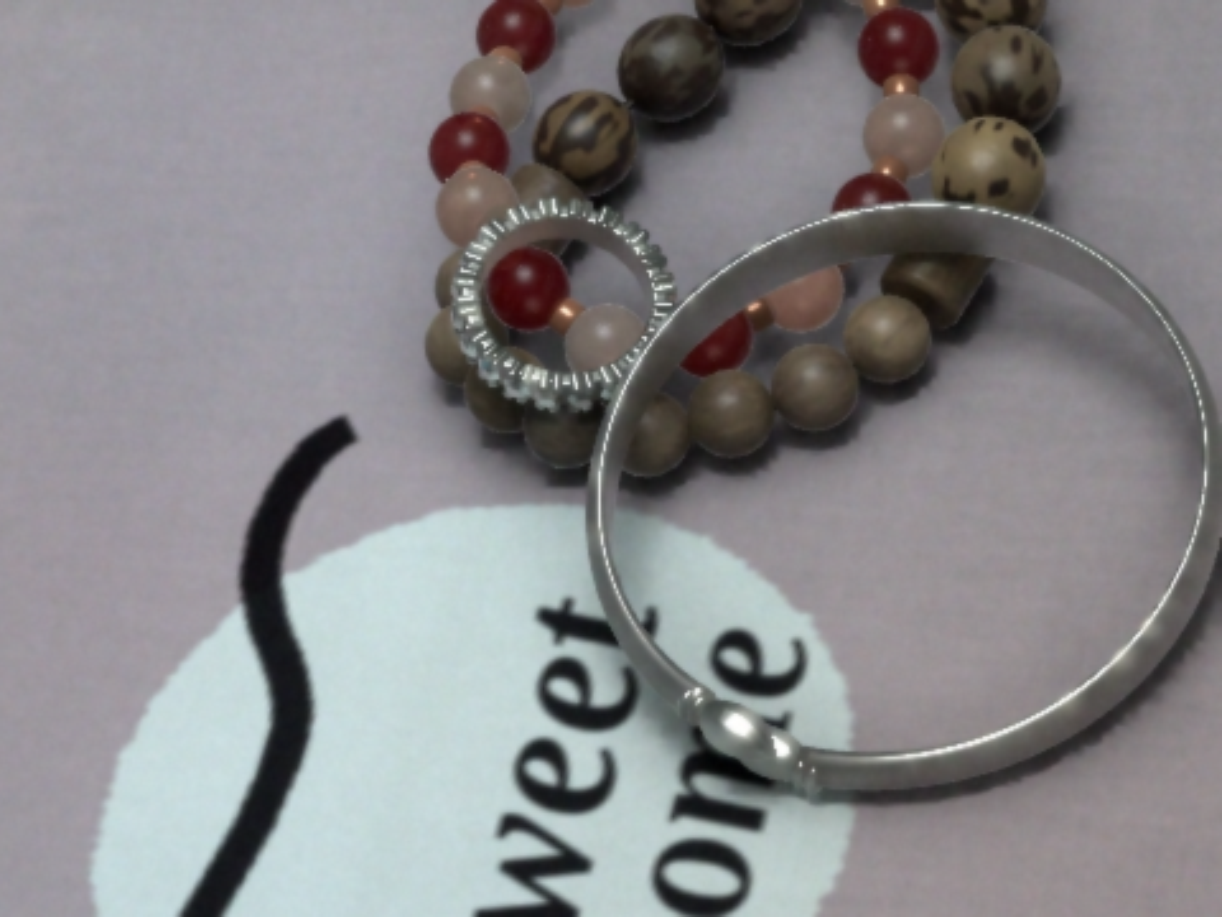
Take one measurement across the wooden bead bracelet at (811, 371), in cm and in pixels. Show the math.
True span ≈ 3.9 cm
Edges: (634, 475), (990, 268)
Span in pixels = √((990 - 634)² + (475 - 268)²) = 412 px
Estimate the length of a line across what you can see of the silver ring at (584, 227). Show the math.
True span ≈ 2.1 cm
Edges: (495, 387), (615, 211)
Span in pixels = √((615 - 495)² + (387 - 211)²) = 213 px
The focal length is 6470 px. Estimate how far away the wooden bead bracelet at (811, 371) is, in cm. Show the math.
Depth = focal length · true span / span in pixels = 6470 · 3.9 / 412 = 61.2 cm
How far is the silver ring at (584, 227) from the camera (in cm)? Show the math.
Depth = focal length · true span / span in pixels = 6470 · 2.1 / 213 = 63.8 cm
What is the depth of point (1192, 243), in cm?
61.3
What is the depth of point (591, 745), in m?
0.59
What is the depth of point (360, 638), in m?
0.61
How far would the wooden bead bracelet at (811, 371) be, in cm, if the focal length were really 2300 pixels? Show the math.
Depth = focal length · true span / span in pixels = 2300 · 3.9 / 412 = 21.8 cm
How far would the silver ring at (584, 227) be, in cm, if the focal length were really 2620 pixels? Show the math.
Depth = focal length · true span / span in pixels = 2620 · 2.1 / 213 = 25.8 cm
